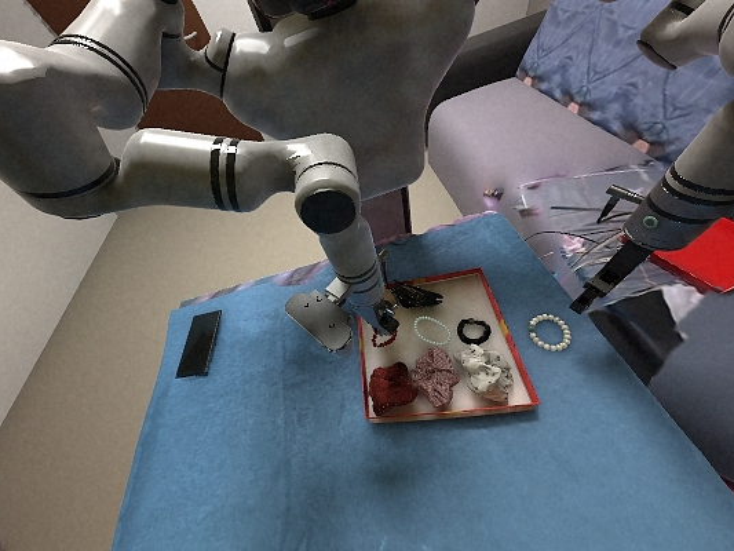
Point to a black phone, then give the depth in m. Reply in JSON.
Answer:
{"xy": [197, 339], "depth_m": 0.621}

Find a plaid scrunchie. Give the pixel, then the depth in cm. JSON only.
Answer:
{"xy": [431, 385], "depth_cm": 45.2}

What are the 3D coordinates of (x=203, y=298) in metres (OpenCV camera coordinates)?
(-0.465, 0.064, 0.706)

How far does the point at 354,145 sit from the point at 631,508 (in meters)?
0.625

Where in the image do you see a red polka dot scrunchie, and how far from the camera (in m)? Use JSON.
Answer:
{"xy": [384, 383], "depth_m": 0.451}

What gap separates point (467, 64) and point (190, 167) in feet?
6.505

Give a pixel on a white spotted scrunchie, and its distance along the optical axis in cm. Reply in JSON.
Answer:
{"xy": [489, 385], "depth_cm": 41.8}

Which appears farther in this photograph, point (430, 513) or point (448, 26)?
point (430, 513)

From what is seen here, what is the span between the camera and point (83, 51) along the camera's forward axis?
20.0 cm

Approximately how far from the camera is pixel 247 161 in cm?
19.4

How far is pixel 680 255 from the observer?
86.2 centimetres

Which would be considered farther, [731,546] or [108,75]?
[731,546]

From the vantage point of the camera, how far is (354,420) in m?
0.477

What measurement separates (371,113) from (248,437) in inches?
23.85

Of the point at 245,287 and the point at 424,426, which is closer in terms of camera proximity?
the point at 424,426

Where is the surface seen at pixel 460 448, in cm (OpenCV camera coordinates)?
(14.5, 27.5, 42.7)

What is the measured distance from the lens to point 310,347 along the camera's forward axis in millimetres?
572

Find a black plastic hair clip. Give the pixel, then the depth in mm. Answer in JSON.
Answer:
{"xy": [405, 298], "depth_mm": 545}

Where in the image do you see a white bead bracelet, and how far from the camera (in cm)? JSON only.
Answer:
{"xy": [544, 316], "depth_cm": 51.0}

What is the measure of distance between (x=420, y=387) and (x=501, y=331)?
189 mm

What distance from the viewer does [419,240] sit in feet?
2.208

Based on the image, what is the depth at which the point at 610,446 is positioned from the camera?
0.400 meters

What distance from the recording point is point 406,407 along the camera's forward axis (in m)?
0.469
